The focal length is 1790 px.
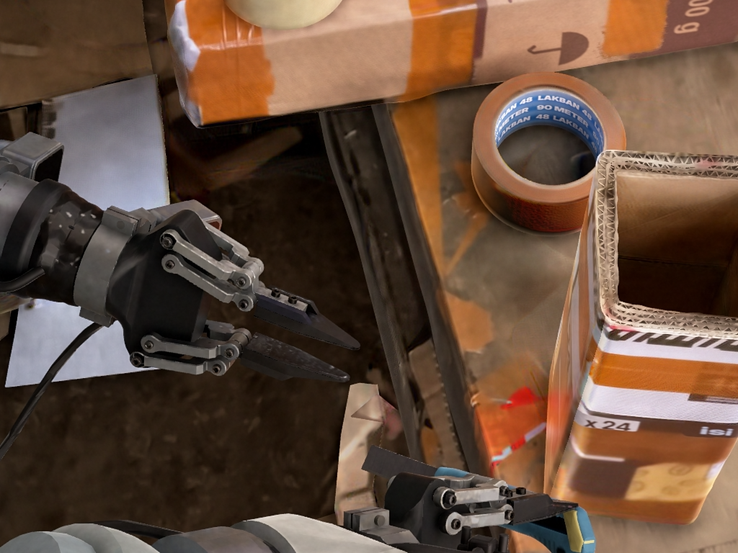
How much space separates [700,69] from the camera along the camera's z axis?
50.86 inches

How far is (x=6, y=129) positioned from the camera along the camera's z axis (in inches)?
62.66

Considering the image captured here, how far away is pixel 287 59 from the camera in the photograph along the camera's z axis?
1.207 meters

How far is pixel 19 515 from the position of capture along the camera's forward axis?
56.24 inches

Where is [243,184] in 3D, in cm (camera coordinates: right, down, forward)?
(-11.0, -8.0, 156.2)

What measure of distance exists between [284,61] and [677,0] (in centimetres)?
27.6

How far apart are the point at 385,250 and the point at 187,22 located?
24.7cm

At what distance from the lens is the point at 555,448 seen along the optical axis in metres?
1.079

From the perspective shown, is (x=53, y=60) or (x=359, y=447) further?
(x=53, y=60)

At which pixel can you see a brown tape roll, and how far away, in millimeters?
(522, 93), 1227 millimeters

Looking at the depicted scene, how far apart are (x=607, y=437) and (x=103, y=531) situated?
1.259ft

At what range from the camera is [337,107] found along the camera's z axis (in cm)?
126.7

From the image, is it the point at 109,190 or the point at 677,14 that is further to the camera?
the point at 109,190

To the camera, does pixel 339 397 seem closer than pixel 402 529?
No

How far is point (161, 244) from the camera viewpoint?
97.2 cm

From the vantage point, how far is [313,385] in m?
1.418

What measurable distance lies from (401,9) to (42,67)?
526mm

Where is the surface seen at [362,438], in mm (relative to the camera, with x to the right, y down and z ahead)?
(-5, 127, 1398)
